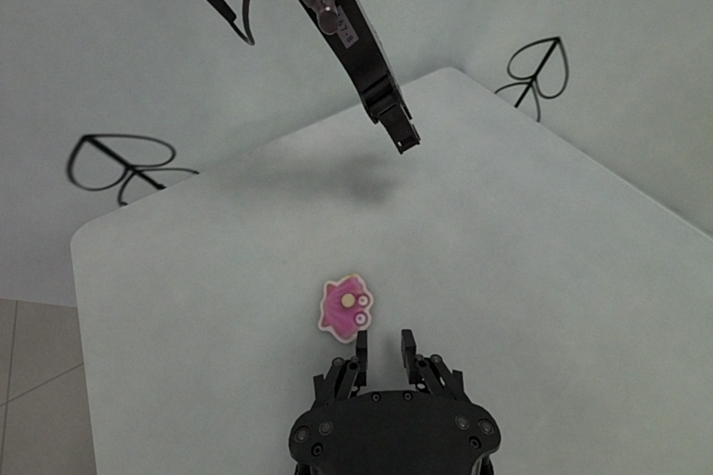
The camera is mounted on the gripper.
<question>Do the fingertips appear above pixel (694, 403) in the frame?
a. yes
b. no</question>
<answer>a.</answer>
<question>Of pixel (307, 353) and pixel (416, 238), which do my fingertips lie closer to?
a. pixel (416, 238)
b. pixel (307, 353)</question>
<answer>b.</answer>
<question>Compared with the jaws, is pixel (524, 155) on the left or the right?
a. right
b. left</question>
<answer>a.</answer>
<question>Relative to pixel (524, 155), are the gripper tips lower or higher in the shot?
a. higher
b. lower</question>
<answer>b.</answer>
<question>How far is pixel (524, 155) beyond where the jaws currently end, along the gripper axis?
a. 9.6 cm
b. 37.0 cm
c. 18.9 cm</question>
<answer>c.</answer>
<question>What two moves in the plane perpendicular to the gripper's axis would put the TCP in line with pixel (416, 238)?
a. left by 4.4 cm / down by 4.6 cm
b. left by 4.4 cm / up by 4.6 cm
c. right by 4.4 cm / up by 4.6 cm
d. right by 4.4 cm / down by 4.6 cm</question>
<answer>c.</answer>
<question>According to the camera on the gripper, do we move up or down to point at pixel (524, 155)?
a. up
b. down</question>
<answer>a.</answer>
